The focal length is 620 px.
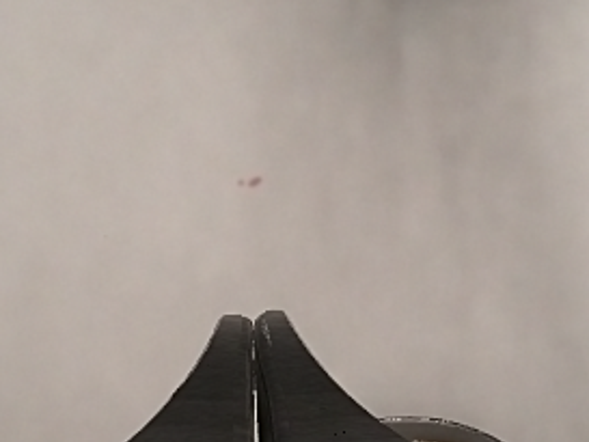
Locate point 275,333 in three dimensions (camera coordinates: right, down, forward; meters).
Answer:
(-0.004, 0.021, 0.112)

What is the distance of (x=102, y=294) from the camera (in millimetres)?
257

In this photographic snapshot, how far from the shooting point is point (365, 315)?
0.301 m

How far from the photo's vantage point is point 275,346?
106 millimetres

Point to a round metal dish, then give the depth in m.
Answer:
(449, 427), 0.265 m

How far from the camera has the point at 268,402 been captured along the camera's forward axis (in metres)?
0.089

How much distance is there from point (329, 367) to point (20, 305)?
0.452ft

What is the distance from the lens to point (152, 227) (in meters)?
0.270

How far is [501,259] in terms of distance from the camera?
33.9cm

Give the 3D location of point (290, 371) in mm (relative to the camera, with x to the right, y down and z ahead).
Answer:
(-1, 24, 97)

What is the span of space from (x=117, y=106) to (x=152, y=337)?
0.102 meters

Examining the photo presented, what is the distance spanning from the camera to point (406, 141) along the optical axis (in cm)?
32.9

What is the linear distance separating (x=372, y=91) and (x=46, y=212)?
17.1 centimetres

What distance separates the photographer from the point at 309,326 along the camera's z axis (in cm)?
28.9
